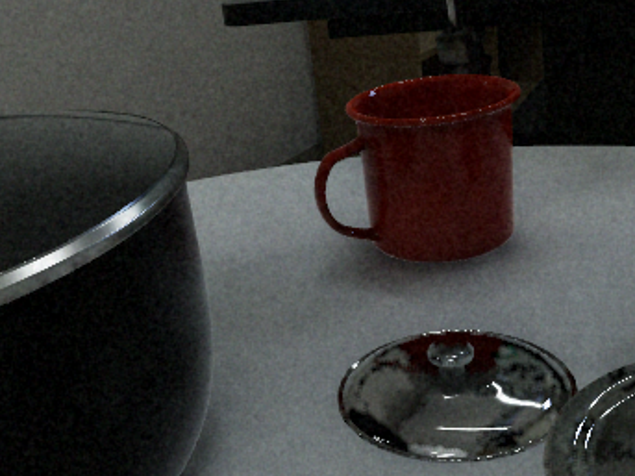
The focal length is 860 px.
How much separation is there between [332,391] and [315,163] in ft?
1.027

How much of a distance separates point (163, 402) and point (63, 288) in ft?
0.206

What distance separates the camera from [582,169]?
56.7 cm

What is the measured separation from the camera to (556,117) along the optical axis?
727 mm

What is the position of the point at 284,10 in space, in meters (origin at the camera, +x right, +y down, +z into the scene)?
(-0.028, -0.187, 0.706)

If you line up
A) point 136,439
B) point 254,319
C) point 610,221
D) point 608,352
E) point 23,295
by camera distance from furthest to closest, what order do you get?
point 610,221 → point 254,319 → point 608,352 → point 136,439 → point 23,295

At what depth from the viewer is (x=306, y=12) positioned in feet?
2.294

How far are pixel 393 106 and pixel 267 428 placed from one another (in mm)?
229

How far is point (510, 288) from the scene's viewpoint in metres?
0.429

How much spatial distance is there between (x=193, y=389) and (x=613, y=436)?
0.147m

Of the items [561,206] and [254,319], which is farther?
[561,206]

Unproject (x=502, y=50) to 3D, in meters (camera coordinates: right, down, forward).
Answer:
(0.269, -0.274, 1.283)

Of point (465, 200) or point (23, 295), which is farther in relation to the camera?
point (465, 200)

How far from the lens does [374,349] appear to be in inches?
15.39

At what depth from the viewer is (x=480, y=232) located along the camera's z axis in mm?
457

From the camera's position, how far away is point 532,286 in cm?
42.8

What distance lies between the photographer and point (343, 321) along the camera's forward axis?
418mm
